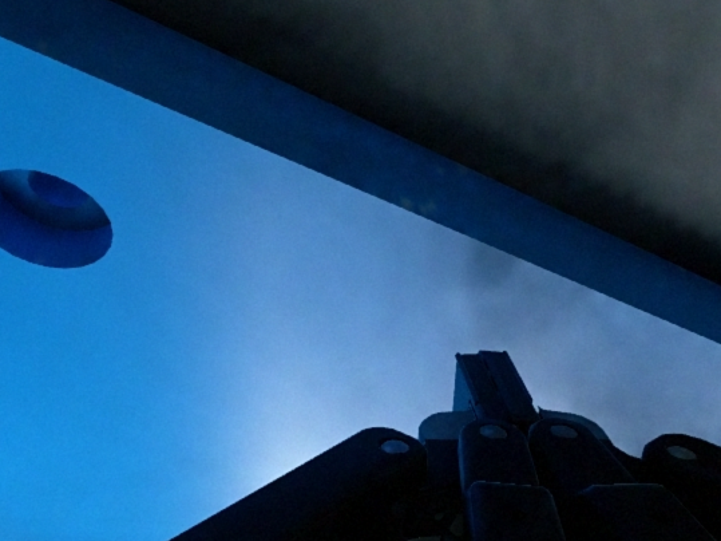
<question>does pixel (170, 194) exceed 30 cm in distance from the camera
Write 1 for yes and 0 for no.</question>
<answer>0</answer>
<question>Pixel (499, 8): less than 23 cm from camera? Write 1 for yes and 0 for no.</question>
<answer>1</answer>
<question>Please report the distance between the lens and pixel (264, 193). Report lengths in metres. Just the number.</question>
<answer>0.142</answer>
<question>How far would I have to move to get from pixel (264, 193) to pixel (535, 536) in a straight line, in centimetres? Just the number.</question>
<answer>8.3</answer>
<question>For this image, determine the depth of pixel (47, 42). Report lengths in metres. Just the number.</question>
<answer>0.120</answer>
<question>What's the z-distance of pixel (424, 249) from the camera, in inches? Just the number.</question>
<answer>6.1</answer>
